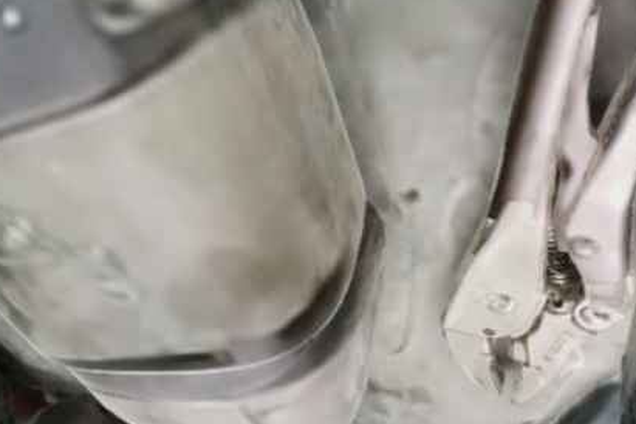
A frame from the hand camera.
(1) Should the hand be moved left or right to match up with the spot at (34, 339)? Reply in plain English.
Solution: To center on the spot at (34, 339), the arm must translate left.
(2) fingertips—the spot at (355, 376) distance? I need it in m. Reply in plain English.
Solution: The distance separating the spot at (355, 376) from the fingertips is 0.085 m.
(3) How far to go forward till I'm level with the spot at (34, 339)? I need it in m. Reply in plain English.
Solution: Looking down the gripper's axis, the fingertips are behind the spot at (34, 339) by 0.035 m.
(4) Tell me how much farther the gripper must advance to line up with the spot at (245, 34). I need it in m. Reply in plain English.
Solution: Along where the gripper points, the separation between its tips and the spot at (245, 34) is 0.043 m.
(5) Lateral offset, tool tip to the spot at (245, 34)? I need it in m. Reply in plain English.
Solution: To be in line with the spot at (245, 34), the fingertips should slide 0.012 m left.
